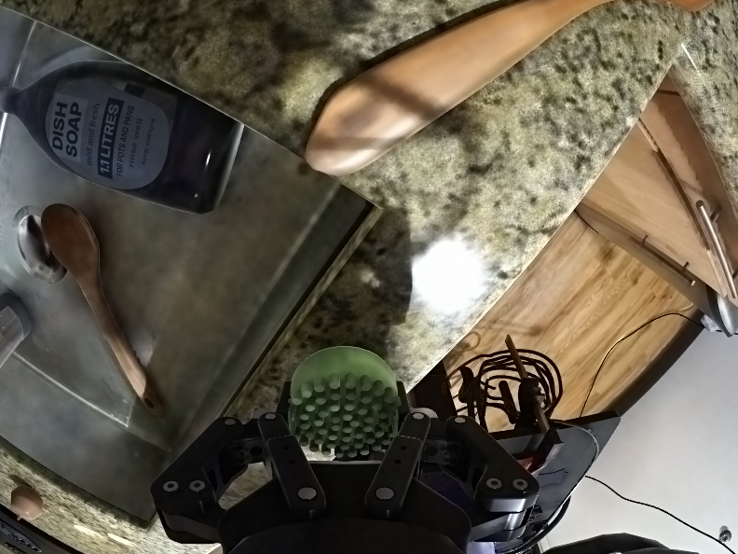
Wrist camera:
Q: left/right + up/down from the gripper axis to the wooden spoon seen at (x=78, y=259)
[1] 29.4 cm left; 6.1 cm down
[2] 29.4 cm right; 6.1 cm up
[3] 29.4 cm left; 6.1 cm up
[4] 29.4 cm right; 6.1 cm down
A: 3
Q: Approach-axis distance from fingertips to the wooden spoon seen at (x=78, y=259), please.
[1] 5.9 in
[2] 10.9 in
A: 1
